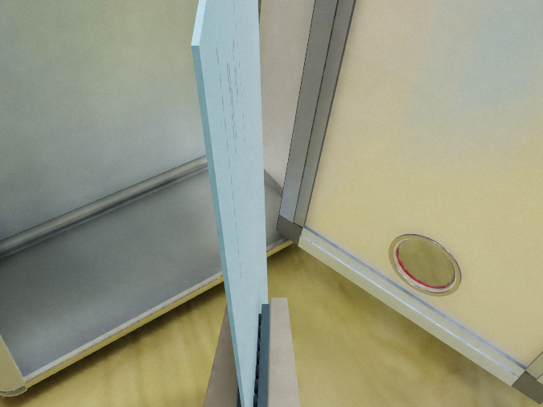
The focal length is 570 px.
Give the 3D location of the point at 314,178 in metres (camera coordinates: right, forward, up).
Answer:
(0.024, 0.318, 0.014)

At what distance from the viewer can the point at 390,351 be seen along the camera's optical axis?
347mm

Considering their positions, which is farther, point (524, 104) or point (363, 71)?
point (363, 71)

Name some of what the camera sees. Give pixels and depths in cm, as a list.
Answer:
- light blue sheet (243,271): 8.8 cm

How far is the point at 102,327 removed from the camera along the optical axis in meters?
0.32

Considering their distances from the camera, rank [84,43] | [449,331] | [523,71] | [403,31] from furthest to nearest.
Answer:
[449,331] > [84,43] > [403,31] > [523,71]

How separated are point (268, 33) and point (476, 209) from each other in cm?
16.0

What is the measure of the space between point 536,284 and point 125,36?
23.8 cm

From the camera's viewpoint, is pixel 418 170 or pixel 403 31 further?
pixel 418 170

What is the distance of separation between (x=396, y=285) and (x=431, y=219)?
0.06m

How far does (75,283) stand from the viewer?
1.108 ft

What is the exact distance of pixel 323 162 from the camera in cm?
30.9

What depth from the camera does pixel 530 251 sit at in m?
0.26

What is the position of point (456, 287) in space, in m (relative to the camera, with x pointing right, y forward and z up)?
(0.097, 0.298, -0.044)

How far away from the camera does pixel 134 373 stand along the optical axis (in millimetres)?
321

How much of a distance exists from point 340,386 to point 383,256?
0.08m

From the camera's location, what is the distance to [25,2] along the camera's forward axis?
0.26 metres

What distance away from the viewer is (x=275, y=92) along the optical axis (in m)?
0.36
